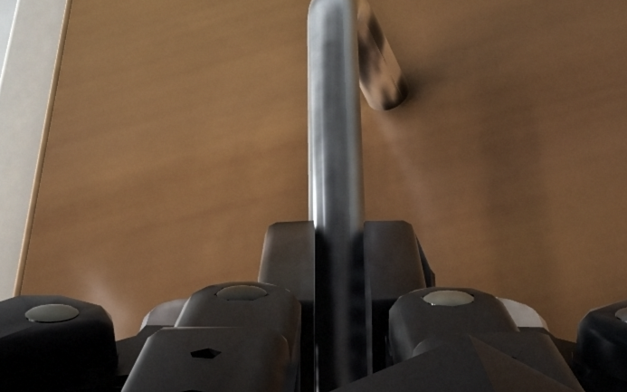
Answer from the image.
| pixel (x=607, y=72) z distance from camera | 22.2 cm |
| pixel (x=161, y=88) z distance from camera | 26.3 cm |
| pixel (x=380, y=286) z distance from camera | 14.9 cm |
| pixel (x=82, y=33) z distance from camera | 28.4 cm |
